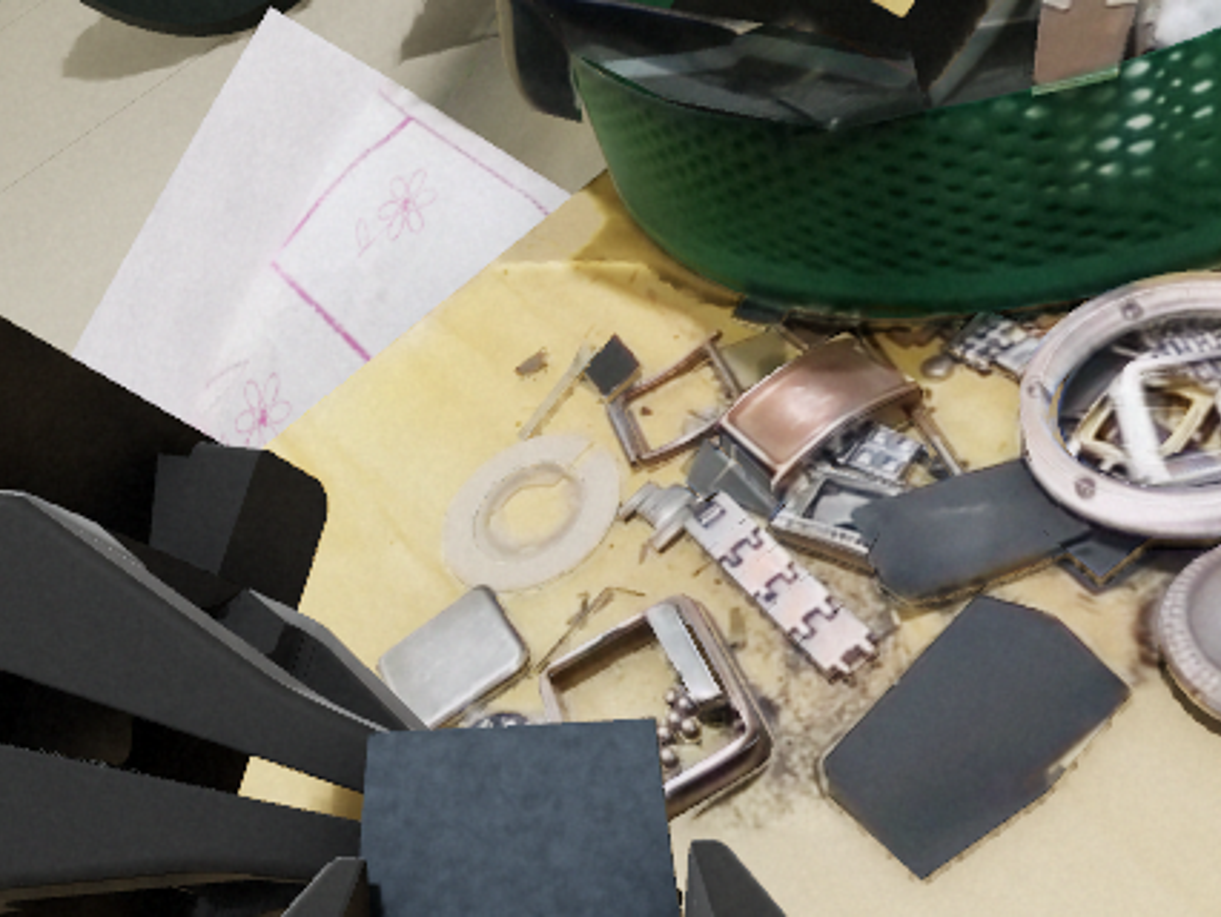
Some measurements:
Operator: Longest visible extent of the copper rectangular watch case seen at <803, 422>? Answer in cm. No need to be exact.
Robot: 4 centimeters
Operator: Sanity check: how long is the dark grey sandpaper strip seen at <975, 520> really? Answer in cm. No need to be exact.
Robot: 4 centimeters
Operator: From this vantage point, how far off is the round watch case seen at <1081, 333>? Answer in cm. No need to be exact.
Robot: 27 centimeters
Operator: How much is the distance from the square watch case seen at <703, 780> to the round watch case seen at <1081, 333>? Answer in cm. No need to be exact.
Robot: 13 centimeters
